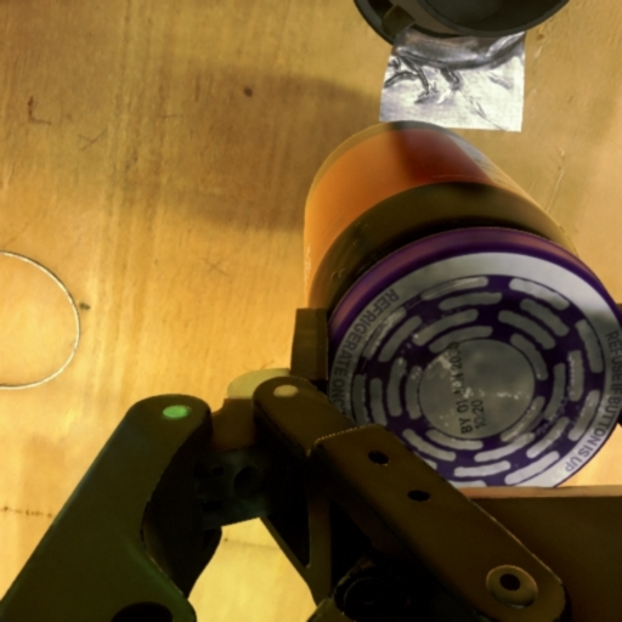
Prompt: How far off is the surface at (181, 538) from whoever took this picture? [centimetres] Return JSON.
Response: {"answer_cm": 10.3}

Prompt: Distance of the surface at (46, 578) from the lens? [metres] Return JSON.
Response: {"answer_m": 0.081}

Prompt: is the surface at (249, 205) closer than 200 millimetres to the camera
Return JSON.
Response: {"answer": false}

